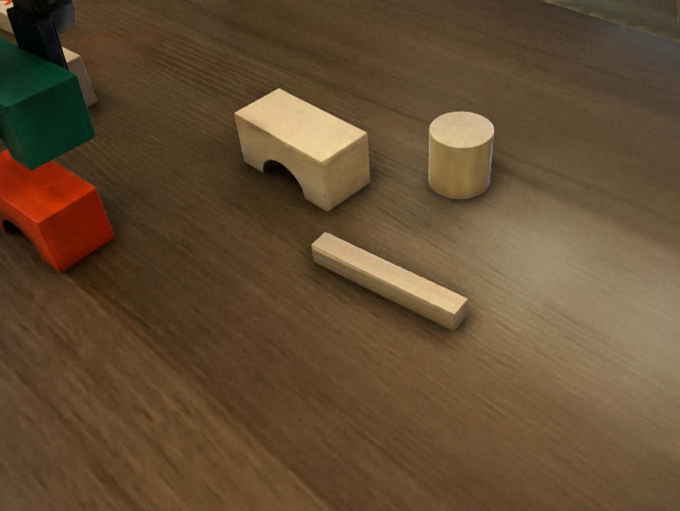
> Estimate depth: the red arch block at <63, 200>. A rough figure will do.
It's 31 cm away.
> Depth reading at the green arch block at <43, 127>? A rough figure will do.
Depth: 29 cm.
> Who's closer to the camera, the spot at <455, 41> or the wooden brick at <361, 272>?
That would be the wooden brick at <361, 272>.
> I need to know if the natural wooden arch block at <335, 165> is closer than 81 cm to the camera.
yes
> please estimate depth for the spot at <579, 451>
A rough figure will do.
24 cm from the camera.
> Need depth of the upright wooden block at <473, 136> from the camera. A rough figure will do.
Roughly 32 cm.
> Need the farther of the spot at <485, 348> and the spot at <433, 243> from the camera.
I'd go with the spot at <433, 243>.
